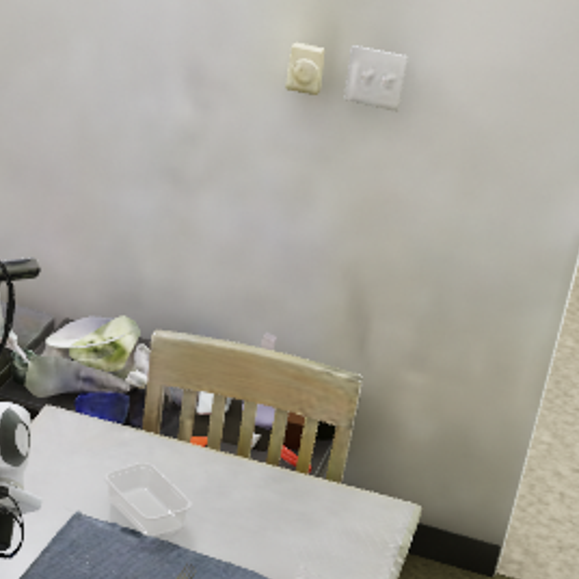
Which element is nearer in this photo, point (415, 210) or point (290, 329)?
point (415, 210)

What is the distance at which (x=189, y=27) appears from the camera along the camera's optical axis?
3.342m

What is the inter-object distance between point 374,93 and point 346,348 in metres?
0.644

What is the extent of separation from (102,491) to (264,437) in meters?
0.779

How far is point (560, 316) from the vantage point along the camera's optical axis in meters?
3.386

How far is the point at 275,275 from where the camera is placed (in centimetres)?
355.5

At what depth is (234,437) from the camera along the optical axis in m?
3.354

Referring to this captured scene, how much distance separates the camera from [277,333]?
3.625 metres

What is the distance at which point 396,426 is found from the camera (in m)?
3.642

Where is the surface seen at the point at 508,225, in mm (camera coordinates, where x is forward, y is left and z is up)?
(3327, -479, 137)

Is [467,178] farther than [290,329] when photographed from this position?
No

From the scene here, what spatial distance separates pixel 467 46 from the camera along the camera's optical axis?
318.0 centimetres

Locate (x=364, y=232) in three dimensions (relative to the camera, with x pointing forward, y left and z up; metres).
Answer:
(3.437, -0.169, 0.129)

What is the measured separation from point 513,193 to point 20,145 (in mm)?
1189

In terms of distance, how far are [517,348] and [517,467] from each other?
324 mm

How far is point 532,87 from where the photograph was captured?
317.8 centimetres
